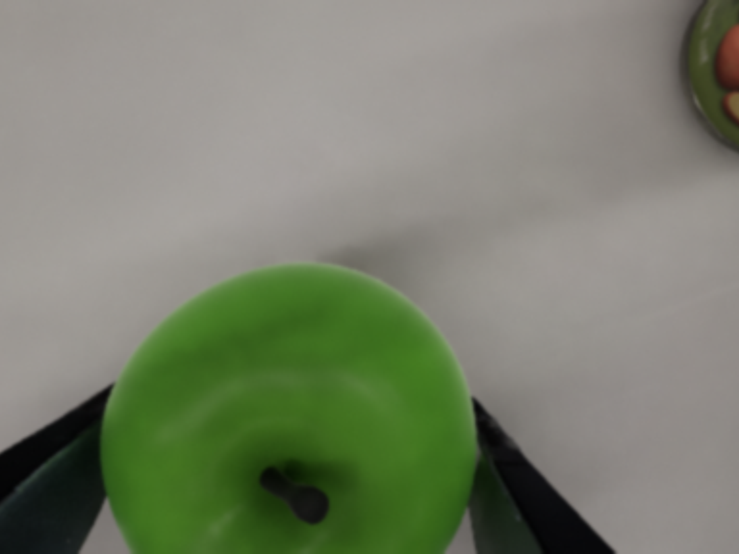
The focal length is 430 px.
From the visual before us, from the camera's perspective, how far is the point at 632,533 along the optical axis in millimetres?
156

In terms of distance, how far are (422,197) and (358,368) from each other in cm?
9.4

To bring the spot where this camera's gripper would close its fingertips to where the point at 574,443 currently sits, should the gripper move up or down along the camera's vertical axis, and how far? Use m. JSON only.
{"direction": "down", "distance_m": 0.028}

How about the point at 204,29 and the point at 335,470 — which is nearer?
the point at 335,470

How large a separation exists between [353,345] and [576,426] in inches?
4.72

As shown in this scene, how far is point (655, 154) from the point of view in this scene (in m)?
0.155

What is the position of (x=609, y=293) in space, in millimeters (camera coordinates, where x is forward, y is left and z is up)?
(155, -86, -6)

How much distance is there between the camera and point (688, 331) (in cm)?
15.6

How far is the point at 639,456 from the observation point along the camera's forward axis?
156 millimetres

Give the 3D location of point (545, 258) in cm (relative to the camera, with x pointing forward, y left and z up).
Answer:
(15.4, -6.3, 0.7)

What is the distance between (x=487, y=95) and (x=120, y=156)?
0.430 ft

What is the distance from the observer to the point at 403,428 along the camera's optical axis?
0.072 meters

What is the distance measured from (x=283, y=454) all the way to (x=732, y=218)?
17.5 centimetres

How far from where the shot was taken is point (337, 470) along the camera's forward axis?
0.238 ft

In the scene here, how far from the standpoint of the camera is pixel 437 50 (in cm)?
15.2

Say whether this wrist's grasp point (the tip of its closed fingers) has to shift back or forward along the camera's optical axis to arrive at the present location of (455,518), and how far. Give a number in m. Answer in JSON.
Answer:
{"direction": "back", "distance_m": 0.031}

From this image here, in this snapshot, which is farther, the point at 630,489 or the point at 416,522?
the point at 630,489

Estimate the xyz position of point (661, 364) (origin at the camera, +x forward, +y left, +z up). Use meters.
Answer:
(0.156, -0.105, -0.032)

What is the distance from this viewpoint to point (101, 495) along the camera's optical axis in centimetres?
9.3

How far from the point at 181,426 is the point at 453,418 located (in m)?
0.047

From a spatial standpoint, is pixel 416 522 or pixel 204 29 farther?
pixel 204 29

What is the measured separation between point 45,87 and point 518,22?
0.549 feet

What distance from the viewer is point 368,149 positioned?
15.2 cm

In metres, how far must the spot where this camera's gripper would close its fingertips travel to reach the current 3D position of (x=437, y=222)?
0.079

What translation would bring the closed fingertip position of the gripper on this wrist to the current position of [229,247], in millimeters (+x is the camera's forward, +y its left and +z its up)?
(42, 32, 42)
